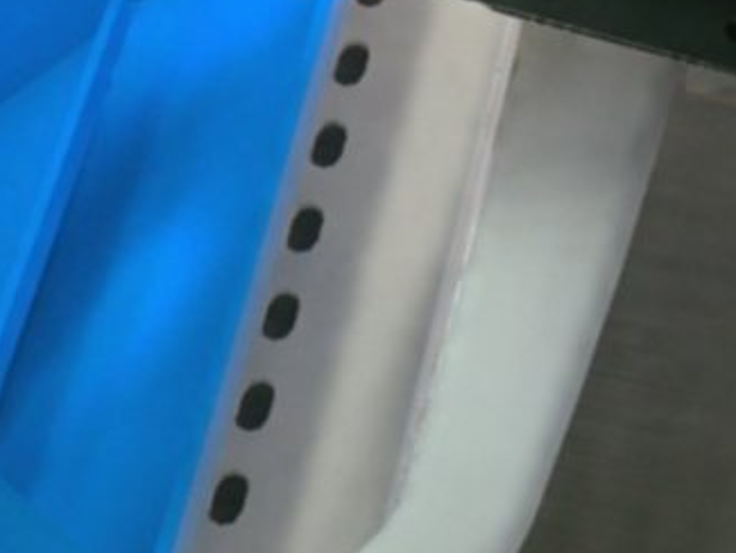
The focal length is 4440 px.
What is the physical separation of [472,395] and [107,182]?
6.49 inches

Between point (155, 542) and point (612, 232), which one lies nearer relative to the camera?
point (612, 232)

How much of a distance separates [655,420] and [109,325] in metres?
0.08

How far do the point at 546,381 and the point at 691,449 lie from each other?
131 millimetres

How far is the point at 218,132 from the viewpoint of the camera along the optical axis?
0.64m

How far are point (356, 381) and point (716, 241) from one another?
61 millimetres

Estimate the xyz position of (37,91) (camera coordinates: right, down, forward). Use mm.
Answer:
(-49, -27, 654)

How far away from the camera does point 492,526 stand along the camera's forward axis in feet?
1.62

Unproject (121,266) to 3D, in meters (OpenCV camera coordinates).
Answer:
(-0.036, -0.001, 0.638)

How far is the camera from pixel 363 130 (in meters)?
0.68

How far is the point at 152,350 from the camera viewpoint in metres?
0.61

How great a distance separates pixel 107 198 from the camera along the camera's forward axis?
65.7cm

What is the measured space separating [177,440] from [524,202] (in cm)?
8.4

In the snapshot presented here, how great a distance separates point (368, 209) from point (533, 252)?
146 mm

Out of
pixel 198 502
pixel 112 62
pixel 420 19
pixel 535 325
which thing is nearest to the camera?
pixel 535 325

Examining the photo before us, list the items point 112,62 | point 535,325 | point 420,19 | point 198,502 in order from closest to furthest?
point 535,325, point 198,502, point 112,62, point 420,19

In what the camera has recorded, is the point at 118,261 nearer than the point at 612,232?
No

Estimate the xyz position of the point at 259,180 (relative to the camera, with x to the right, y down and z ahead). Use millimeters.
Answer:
(-15, -13, 622)

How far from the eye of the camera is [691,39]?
19.23 inches

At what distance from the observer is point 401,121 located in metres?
0.68

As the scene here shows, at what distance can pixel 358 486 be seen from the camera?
24.76 inches

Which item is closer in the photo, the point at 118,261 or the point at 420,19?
the point at 118,261

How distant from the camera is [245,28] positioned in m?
0.66
